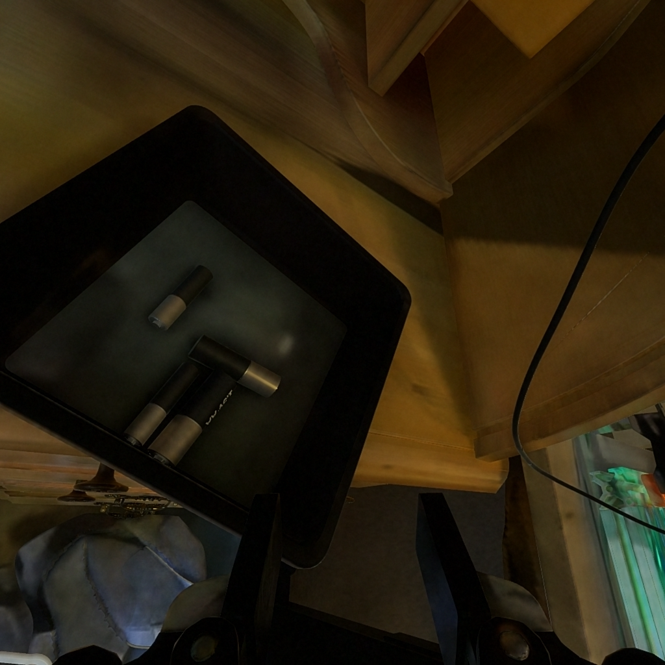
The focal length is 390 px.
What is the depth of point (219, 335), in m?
0.220
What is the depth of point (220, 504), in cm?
14.4
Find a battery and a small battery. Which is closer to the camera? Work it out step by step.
Battery: at (193, 423), depth: about 18.1 cm
Small battery: at (191, 290), depth: about 21.0 cm
Compare the depths: 18.1 < 21.0
Closer to the camera: battery
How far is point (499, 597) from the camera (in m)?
0.084
